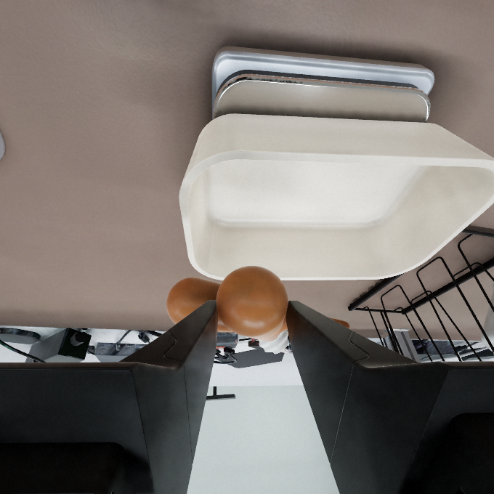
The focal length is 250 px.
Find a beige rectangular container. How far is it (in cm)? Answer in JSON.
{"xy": [364, 210], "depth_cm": 24.0}
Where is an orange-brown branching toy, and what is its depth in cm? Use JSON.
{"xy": [258, 294], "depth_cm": 9.2}
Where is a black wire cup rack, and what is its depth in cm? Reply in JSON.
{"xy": [454, 271], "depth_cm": 40.4}
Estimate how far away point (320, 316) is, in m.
0.089
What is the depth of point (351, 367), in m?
0.060
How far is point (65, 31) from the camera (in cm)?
15.4
